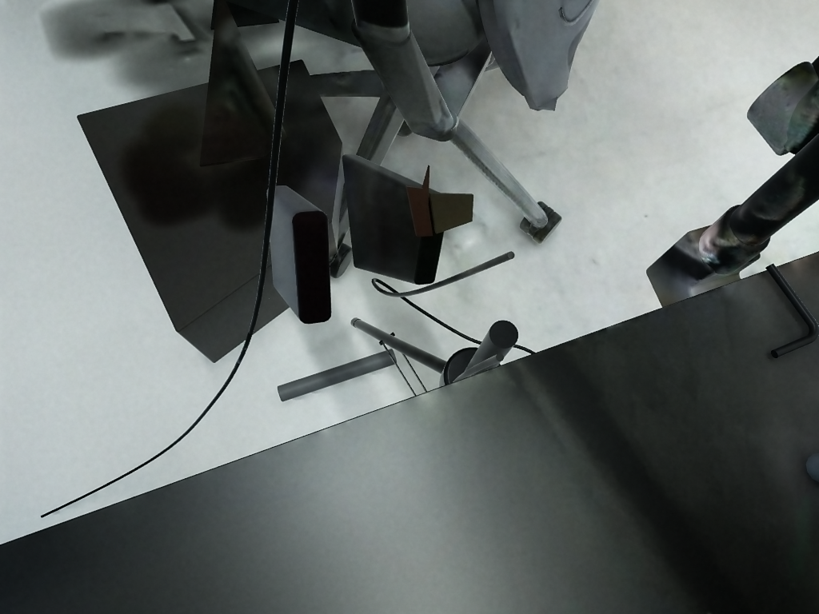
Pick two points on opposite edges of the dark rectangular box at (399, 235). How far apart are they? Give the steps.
True size ≈ 11.2 cm
Edges: (394, 278), (408, 178)
Size in the image = √((408 - 394)² + (278 - 178)²) = 101 px
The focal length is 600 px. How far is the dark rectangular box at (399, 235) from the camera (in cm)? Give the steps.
Distance from the camera = focal length × true size / size in the image = 600 × 11.2 / 101 = 66.5 cm
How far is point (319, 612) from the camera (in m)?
0.269
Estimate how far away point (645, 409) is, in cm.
30.4
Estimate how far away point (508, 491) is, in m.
0.289
